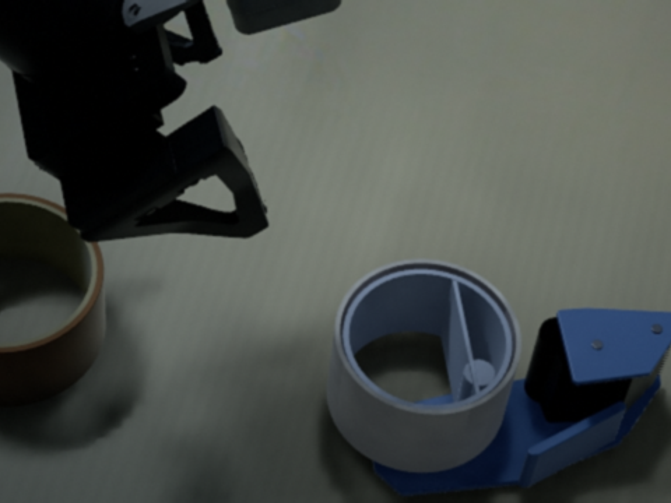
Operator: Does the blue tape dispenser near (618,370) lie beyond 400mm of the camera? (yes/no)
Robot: Yes
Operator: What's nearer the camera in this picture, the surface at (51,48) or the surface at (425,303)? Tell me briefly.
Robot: Looks like the surface at (51,48).
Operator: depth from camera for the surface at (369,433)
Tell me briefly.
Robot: Roughly 850mm from the viewpoint.
